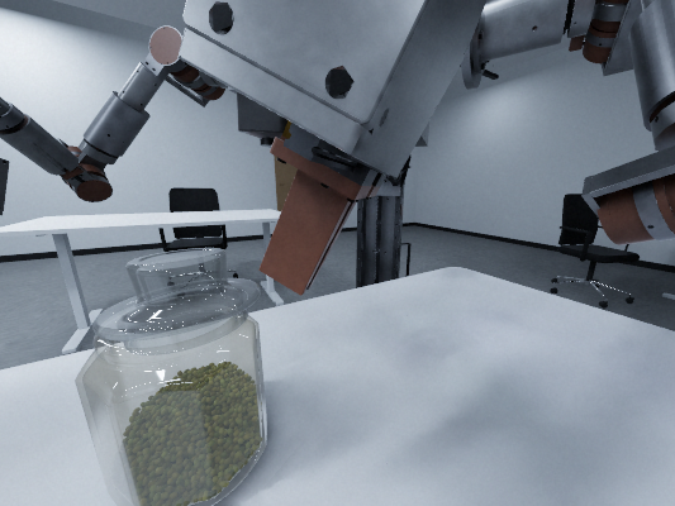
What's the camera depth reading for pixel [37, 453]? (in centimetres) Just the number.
26.8
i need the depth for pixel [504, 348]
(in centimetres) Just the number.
38.5
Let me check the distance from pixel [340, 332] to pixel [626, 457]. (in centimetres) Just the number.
35.4
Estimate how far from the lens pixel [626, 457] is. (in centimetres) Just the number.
21.9
